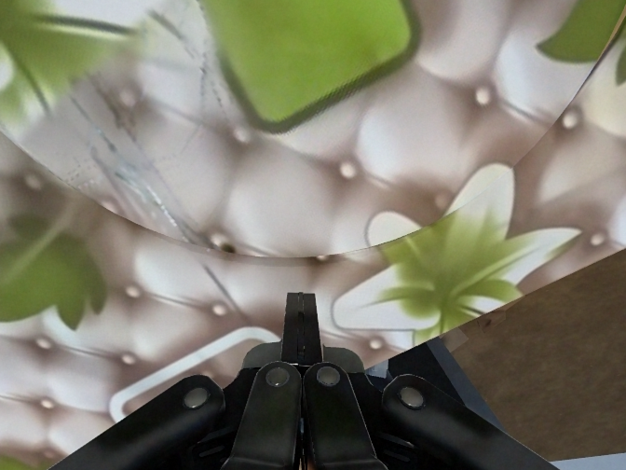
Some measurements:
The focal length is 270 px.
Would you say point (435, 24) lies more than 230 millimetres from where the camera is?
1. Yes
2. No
2. No
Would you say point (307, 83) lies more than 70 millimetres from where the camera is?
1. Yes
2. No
1. Yes
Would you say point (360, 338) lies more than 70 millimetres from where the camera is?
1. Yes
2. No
1. Yes
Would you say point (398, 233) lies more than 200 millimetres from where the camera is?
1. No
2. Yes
1. No
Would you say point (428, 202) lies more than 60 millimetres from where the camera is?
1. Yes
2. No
1. Yes
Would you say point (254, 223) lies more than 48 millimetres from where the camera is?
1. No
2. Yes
2. Yes
